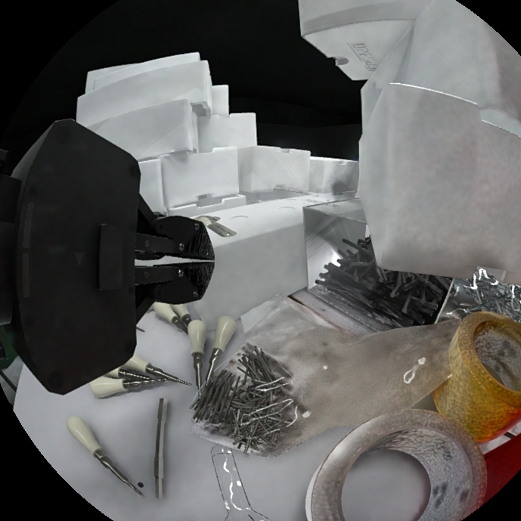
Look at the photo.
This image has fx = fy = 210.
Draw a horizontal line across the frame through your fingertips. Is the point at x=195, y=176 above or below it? above
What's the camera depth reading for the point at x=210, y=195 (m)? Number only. 0.417
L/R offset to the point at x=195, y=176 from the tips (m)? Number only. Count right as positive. -0.124
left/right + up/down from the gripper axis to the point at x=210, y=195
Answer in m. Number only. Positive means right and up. (-0.108, 0.141)
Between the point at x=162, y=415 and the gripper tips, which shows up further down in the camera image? the point at x=162, y=415
